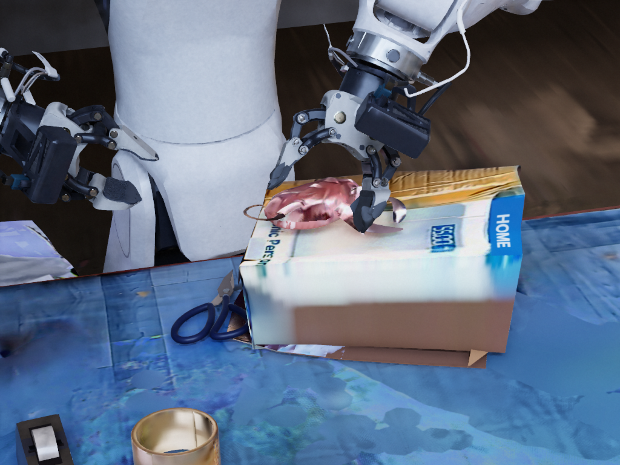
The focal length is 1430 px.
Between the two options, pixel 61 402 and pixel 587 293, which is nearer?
pixel 61 402

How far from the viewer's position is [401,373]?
1.544 meters

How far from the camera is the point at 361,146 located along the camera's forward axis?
4.641 feet

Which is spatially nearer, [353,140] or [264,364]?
[353,140]

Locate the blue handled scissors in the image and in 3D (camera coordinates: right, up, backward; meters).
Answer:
(229, 283), at (-0.097, -0.061, -1.719)

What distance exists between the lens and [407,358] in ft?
5.124

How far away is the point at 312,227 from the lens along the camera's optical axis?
1.541m

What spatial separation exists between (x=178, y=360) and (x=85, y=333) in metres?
0.130

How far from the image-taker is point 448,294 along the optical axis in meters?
1.517

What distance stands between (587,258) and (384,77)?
0.491 metres

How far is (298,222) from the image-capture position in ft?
5.049

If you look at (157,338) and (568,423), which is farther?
(157,338)

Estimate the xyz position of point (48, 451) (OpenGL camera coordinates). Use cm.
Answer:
(-24.8, -20.8, -135.8)

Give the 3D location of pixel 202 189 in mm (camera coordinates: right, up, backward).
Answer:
(-144, 58, -1916)

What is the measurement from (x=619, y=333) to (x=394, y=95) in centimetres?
40.3

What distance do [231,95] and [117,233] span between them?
1.169 ft

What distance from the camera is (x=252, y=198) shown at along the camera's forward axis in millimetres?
1959

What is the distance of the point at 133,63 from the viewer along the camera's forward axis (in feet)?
6.045
